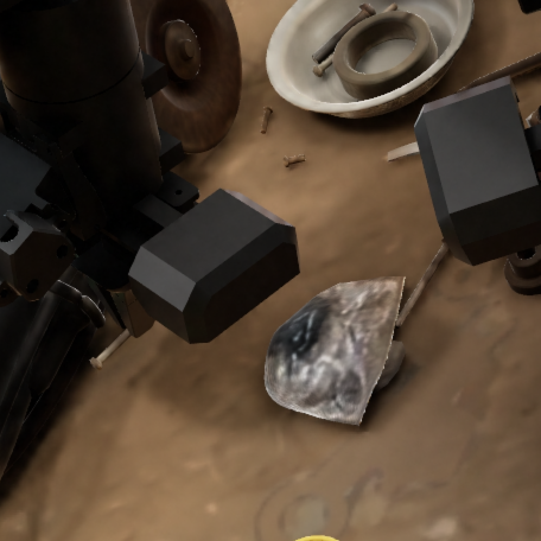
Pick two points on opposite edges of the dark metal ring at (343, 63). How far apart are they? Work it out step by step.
Physical size ≈ 4.9 cm
Edge pixels: (337, 75), (429, 29)
Apparent size = √((429 − 337)² + (75 − 29)²) = 103 px
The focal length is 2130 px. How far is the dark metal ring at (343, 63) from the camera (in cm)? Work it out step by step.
Distance from the camera = focal length × physical size / apparent size = 2130 × 4.9 / 103 = 101.3 cm
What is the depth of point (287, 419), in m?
0.919
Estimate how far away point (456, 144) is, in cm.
77.5
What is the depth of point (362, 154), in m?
1.007
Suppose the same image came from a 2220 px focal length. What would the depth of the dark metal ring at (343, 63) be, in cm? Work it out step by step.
Distance from the camera = focal length × physical size / apparent size = 2220 × 4.9 / 103 = 105.6 cm
